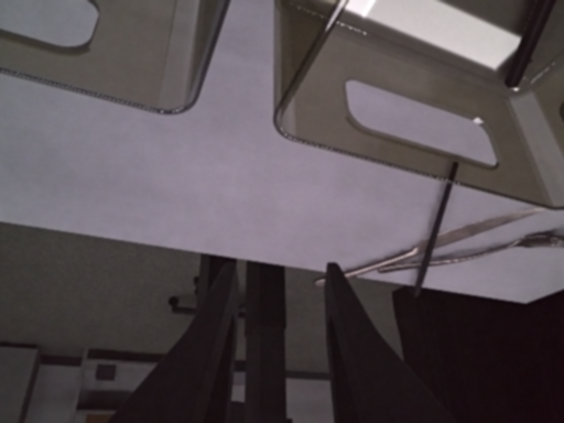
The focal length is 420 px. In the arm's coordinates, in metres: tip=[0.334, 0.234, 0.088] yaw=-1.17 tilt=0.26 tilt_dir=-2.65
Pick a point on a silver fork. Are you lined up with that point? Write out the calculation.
Silver fork: pixel (553, 240)
Spot straight below the gripper: (275, 27)
Gap right in the picture: about 0.252 m
Gap up in the picture: about -0.218 m
Picture right, in the arm's axes = (cos(yaw), sin(yaw)) = (cos(-1.17), sin(-1.17)) = (0.390, -0.921)
Picture up, in the arm's axes = (-sin(yaw), cos(yaw)) = (0.921, 0.390)
Move = gap right * picture right + gap up * picture up = 0.252 * (0.390, -0.921) + (-0.218) * (0.921, 0.390) = (-0.102, -0.317) m
Goal = tip + move = (0.334, 0.234) + (-0.102, -0.317) = (0.232, -0.083) m
Distance to move = sqrt((-0.102)^2 + (-0.317)^2) = 0.333 m
Lined up (within 0.02 m)? 0.333 >= 0.02, so no
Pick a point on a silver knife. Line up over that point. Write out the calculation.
Silver knife: pixel (469, 230)
Spot straight below the gripper: (275, 27)
Gap right in the picture: about 0.170 m
Gap up in the picture: about -0.201 m
Picture right, in the arm's axes = (cos(yaw), sin(yaw)) = (cos(-1.17), sin(-1.17)) = (0.390, -0.921)
Picture up, in the arm's axes = (-sin(yaw), cos(yaw)) = (0.921, 0.390)
Move = gap right * picture right + gap up * picture up = 0.170 * (0.390, -0.921) + (-0.201) * (0.921, 0.390) = (-0.119, -0.235) m
Goal = tip + move = (0.334, 0.234) + (-0.119, -0.235) = (0.215, -0.001) m
Distance to move = sqrt((-0.119)^2 + (-0.235)^2) = 0.263 m
Already lined up (within 0.02 m)? 0.263 >= 0.02, so no
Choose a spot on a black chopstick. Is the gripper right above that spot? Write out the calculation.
Black chopstick: pixel (513, 71)
Spot straight below the gripper: (275, 27)
Gap right in the picture: about 0.120 m
Gap up in the picture: about -0.019 m
Picture right, in the arm's axes = (cos(yaw), sin(yaw)) = (cos(-1.17), sin(-1.17)) = (0.390, -0.921)
Picture up, in the arm's axes = (-sin(yaw), cos(yaw)) = (0.921, 0.390)
Move = gap right * picture right + gap up * picture up = 0.120 * (0.390, -0.921) + (-0.019) * (0.921, 0.390) = (0.029, -0.118) m
Goal = tip + move = (0.334, 0.234) + (0.029, -0.118) = (0.363, 0.116) m
Distance to move = sqrt(0.029^2 + (-0.118)^2) = 0.122 m
Lined up (within 0.02 m)? 0.122 >= 0.02, so no
